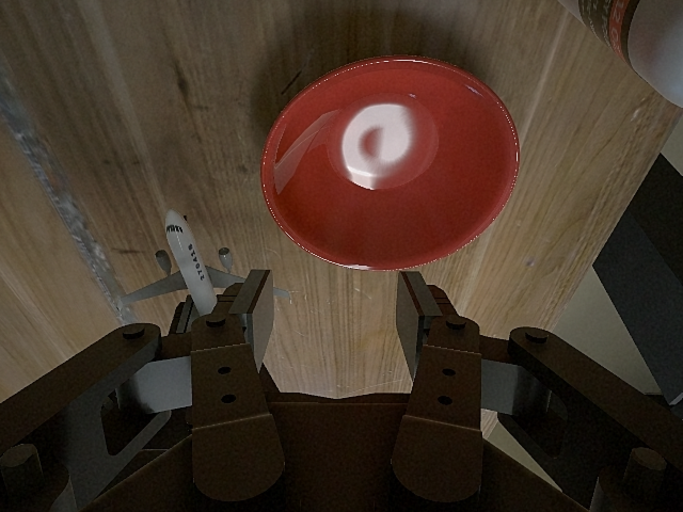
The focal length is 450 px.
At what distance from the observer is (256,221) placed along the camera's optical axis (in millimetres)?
391

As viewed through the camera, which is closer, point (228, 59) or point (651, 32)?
point (651, 32)

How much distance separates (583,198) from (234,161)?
286 mm

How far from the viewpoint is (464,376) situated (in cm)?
8.6

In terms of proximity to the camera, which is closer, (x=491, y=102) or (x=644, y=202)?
(x=491, y=102)

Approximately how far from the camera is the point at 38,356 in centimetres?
53.6

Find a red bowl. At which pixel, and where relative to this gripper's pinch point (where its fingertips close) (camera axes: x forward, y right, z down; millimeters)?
(396, 157), offset (183, 43, -90)

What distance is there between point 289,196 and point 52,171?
0.192 metres

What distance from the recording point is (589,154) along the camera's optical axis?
1.137 ft

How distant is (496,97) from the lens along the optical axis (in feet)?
0.828

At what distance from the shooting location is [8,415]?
80 millimetres

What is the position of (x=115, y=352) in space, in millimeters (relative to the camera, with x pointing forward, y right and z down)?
(100, -50, 21)

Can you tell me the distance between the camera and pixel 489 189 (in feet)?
1.017

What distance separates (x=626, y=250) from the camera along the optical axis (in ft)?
2.432

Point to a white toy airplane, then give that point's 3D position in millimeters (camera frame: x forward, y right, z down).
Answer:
(187, 273), at (299, -102, 12)

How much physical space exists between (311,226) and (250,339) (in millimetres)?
216

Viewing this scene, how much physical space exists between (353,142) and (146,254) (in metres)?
0.223

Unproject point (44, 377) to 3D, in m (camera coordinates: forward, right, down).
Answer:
(0.091, -0.060, 0.024)

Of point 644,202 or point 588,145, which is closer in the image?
point 588,145
